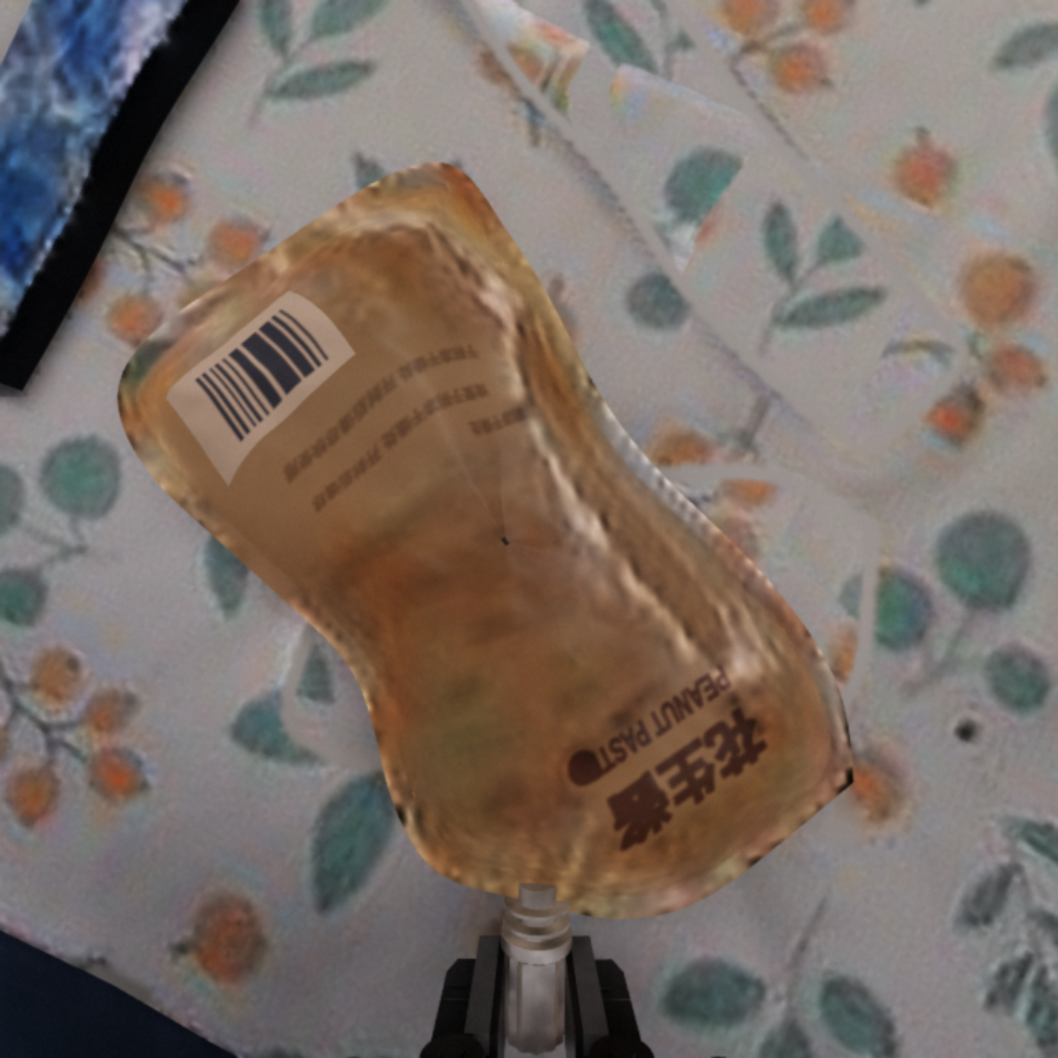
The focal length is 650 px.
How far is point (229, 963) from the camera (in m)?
0.223
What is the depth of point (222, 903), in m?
0.224
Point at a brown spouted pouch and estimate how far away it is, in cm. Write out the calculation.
Location: (668, 750)
Edges: (282, 242), (698, 900)
Span in the image = √((698 - 282)² + (900 - 242)²) = 778 px
True span ≈ 18.5 cm
Distance = focal length · true span / span in the image = 650 · 18.5 / 778 = 15.5 cm
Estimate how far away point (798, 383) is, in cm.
23.5
